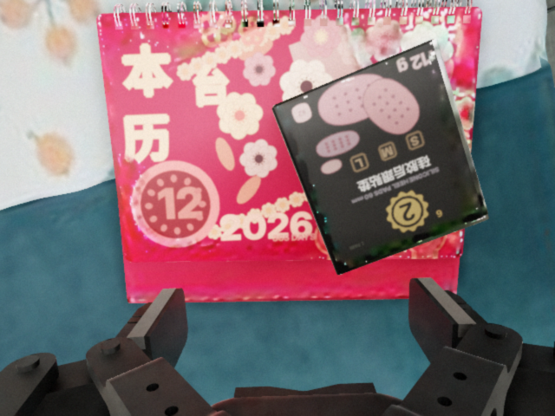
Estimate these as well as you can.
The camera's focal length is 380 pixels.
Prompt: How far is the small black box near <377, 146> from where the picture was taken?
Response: Maybe 6.7 inches.

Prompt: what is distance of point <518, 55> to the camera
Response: 8.8 inches or so.

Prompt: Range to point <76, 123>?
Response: About 9.1 inches.

